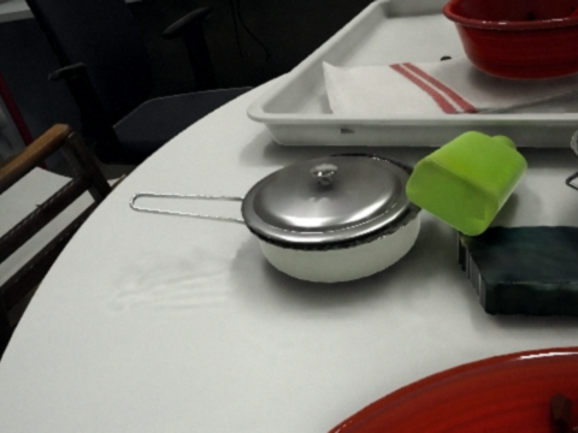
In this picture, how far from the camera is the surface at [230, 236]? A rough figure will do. 30 centimeters.
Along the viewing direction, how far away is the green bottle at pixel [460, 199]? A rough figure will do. 22 centimeters.
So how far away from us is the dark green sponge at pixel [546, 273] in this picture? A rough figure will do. 20 centimeters.
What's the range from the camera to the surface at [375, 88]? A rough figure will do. 42 centimeters.
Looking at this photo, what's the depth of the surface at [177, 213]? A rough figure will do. 28 centimeters.
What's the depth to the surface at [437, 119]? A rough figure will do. 32 centimeters.
